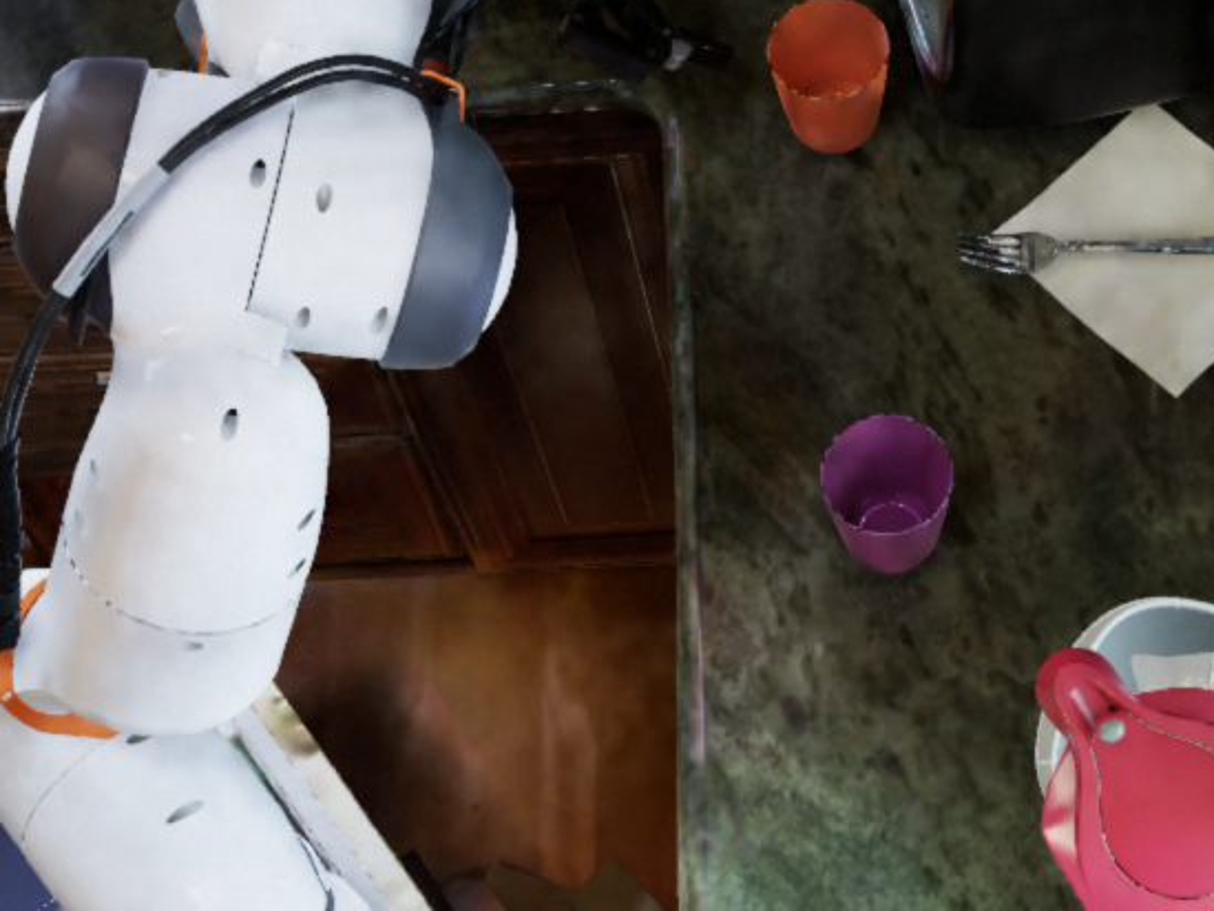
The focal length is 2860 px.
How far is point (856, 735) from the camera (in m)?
1.66
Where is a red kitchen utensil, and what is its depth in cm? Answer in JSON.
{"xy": [1170, 854], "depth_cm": 151.2}
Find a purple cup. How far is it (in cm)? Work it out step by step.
Position in the image: (898, 500)
Opposite edges: (886, 415), (886, 572)
Apparent span = 572 - 415 = 157 px
Real span ~ 9.5 cm
Distance from the camera = focal length * real span / apparent span = 2860 * 9.5 / 157 = 173.1 cm
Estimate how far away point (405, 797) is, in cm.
264.1
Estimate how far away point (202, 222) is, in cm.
118.8
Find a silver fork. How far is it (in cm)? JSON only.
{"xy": [1035, 246], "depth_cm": 179.1}
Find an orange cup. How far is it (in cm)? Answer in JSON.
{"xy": [814, 80], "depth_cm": 185.9}
